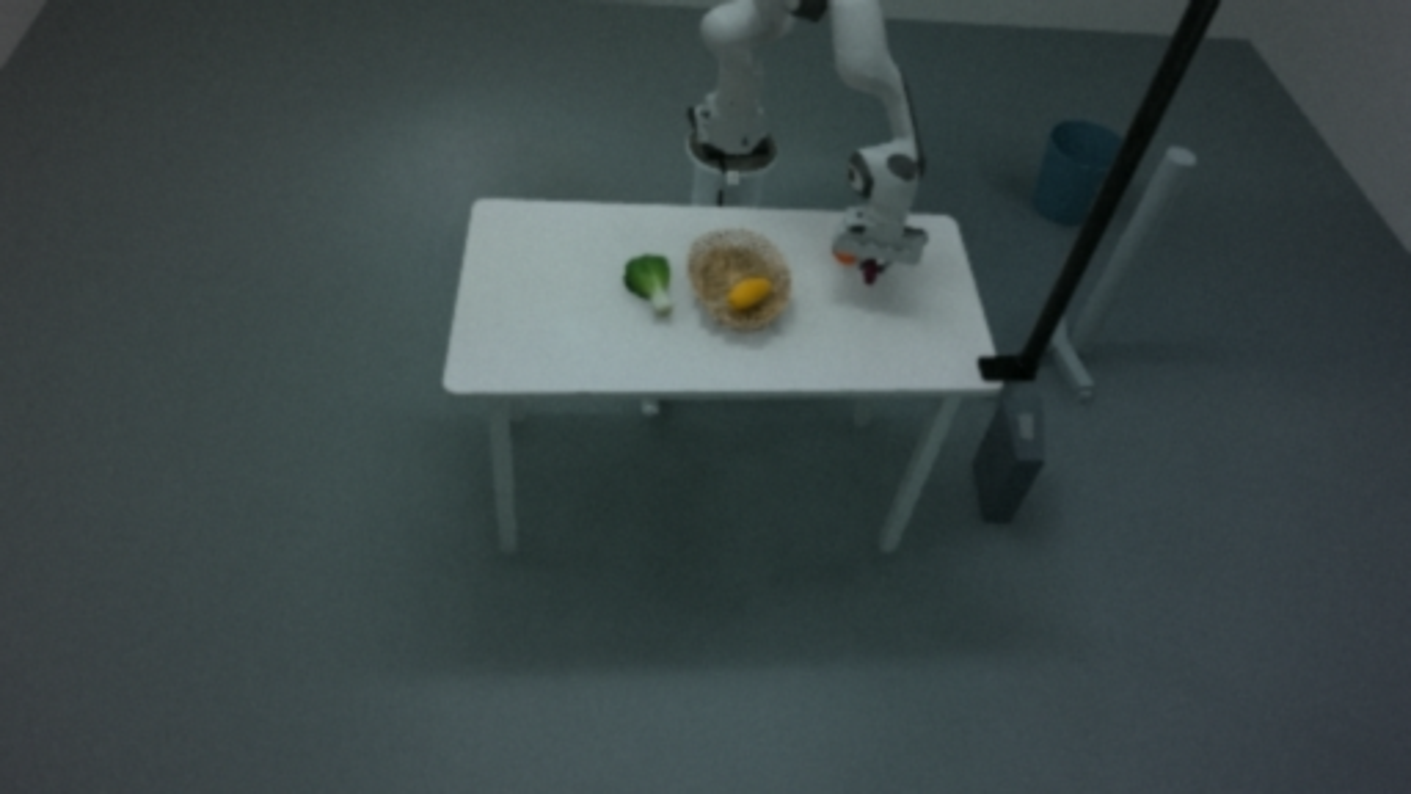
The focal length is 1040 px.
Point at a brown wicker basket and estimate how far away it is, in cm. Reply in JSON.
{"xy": [720, 263], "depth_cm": 242.6}
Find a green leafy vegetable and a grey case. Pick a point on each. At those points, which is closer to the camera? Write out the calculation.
Green leafy vegetable: pixel (654, 271), depth ≈ 231.6 cm
Grey case: pixel (1007, 467), depth ≈ 279.4 cm
Comparison: 231.6 < 279.4
Closer to the camera: green leafy vegetable
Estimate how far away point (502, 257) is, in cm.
237.7
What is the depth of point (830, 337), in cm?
231.4
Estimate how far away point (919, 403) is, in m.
3.228
